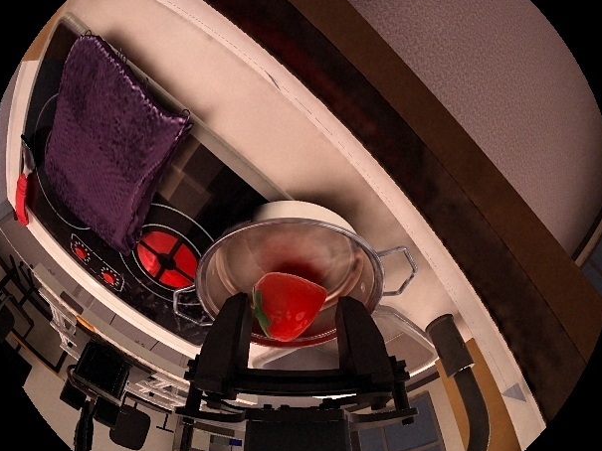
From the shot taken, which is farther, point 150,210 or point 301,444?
point 150,210

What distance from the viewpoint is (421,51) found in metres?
0.528

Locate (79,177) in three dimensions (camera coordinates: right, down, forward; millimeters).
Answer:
(-139, -30, 86)

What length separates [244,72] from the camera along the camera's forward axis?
8.4cm

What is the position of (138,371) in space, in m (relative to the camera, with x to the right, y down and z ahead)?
(-0.283, 0.257, 0.255)

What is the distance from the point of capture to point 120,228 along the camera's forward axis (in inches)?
4.07

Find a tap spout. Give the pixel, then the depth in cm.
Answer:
[464,387], 12.6 cm

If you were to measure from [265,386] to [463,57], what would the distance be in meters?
1.064

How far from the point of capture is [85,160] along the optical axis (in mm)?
82

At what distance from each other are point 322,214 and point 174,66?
0.353 ft

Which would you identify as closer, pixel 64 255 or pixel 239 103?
pixel 239 103

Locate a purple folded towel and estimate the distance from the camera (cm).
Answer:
[127, 140], 8.0 cm

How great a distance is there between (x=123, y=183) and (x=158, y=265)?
2.73 inches

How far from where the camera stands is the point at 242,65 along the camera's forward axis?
0.082 meters

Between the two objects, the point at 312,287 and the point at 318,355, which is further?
the point at 318,355

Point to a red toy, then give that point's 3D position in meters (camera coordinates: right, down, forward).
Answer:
[291, 300], at (-0.005, 0.039, 0.109)

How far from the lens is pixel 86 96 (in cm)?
6.4

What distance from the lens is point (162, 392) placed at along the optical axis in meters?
0.380

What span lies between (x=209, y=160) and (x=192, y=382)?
0.107m

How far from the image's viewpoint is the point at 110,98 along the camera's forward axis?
6.8 centimetres
